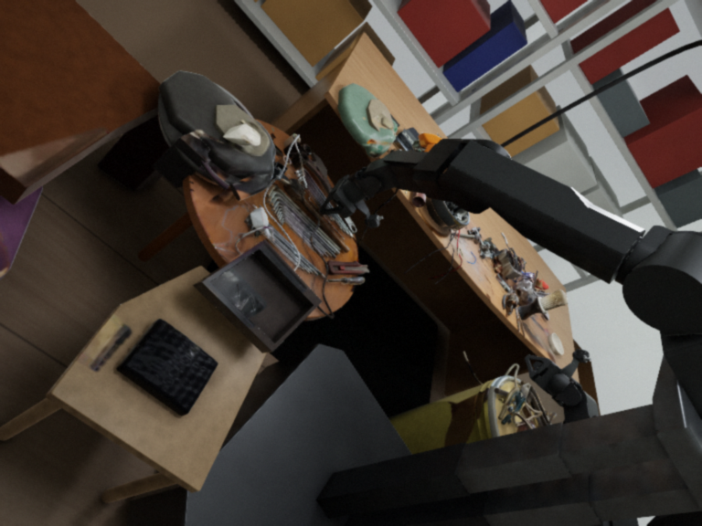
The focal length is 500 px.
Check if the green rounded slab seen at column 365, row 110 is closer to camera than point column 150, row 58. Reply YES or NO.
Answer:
YES.
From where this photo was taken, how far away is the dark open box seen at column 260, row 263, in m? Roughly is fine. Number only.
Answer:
1.0
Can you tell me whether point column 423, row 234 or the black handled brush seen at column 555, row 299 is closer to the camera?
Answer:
black handled brush seen at column 555, row 299
